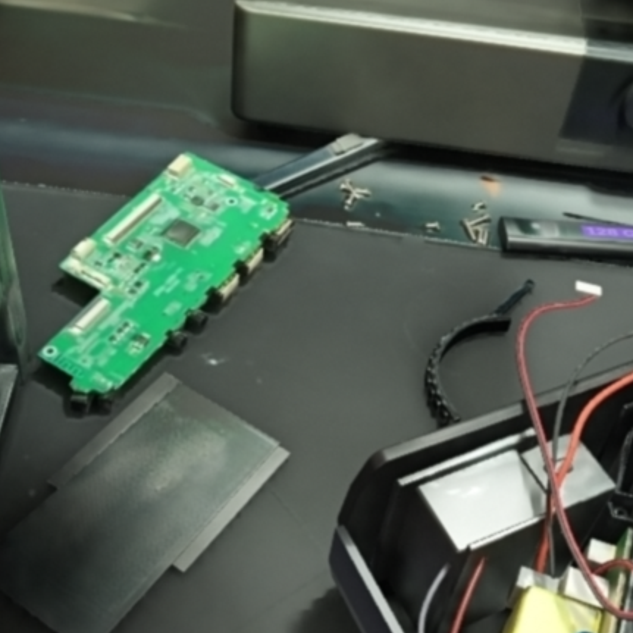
how long is the dark flat sheet -> 98 mm
